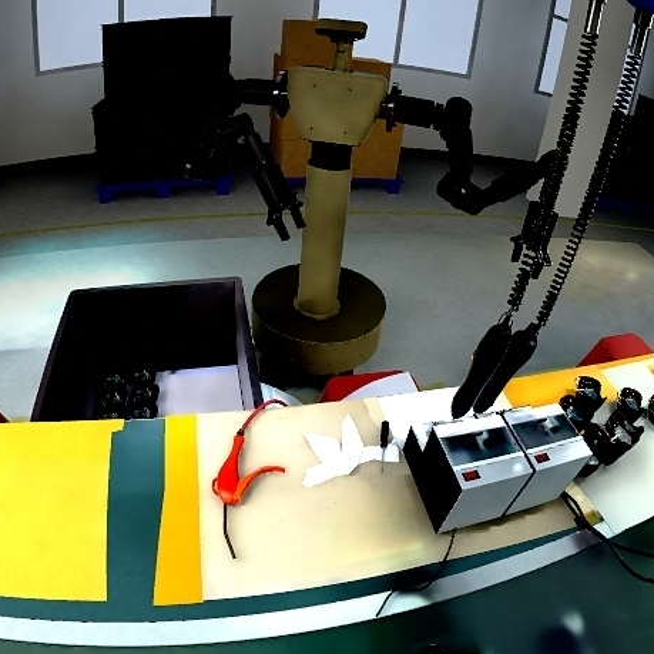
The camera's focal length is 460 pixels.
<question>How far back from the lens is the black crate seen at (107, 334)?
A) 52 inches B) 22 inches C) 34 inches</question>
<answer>A)</answer>
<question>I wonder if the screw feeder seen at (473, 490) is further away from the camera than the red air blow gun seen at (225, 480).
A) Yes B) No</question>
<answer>B)</answer>
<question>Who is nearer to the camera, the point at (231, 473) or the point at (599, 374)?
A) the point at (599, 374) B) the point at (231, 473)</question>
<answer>B)</answer>
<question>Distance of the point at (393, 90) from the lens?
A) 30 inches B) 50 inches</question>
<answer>B)</answer>
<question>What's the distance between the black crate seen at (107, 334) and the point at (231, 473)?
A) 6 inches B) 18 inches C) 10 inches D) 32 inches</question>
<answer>D)</answer>
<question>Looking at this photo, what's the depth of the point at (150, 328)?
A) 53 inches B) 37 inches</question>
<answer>A)</answer>
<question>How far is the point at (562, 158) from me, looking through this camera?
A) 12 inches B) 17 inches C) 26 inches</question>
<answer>B)</answer>
